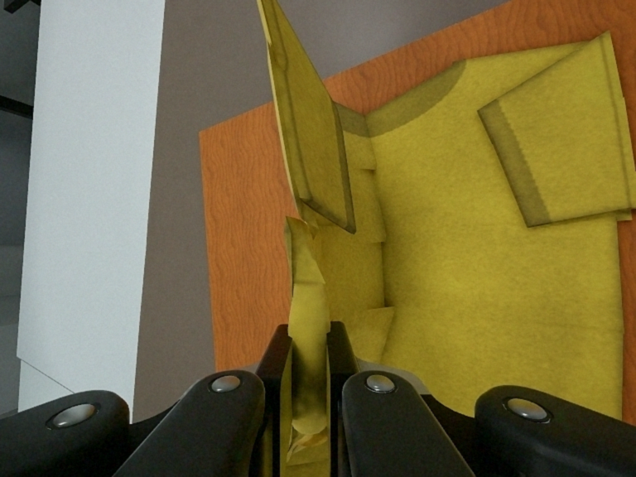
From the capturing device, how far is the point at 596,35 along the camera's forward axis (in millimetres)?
180

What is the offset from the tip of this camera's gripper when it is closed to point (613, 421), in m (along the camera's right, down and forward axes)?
(0.039, -0.014, -0.052)

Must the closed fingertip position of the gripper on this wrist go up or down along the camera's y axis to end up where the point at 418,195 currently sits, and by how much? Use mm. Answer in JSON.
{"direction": "up", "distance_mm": 74}

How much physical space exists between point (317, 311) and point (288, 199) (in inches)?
8.78

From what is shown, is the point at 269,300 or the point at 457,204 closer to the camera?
the point at 457,204

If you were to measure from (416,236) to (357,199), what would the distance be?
0.197 ft

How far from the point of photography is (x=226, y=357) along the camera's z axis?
31.8cm

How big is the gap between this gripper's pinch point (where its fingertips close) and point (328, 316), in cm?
1.9

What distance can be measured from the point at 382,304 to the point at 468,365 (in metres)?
0.079

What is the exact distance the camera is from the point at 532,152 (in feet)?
0.611

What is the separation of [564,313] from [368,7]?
0.430 meters

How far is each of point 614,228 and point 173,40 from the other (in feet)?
2.416

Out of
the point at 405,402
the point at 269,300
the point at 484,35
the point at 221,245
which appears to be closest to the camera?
the point at 405,402

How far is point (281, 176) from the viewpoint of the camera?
0.289 m

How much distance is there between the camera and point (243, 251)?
0.309m

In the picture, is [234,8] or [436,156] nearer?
[436,156]

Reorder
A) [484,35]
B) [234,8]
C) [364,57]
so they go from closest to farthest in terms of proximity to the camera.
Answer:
1. [484,35]
2. [364,57]
3. [234,8]

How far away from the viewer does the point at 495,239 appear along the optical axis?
198 millimetres

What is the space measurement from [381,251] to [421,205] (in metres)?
0.052

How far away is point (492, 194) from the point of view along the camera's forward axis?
7.86 inches

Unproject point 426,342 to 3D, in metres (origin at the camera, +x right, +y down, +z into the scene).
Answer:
(0.090, 0.087, 0.217)

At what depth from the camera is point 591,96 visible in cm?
17.4

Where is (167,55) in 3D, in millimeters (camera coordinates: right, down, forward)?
(-315, -384, 544)

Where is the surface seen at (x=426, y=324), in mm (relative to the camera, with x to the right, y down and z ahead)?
(91, 72, 217)

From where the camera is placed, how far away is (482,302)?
0.659 feet

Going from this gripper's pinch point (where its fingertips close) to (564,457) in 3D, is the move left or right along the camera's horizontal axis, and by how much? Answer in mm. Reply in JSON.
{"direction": "right", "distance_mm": 29}

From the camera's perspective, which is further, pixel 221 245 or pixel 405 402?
pixel 221 245
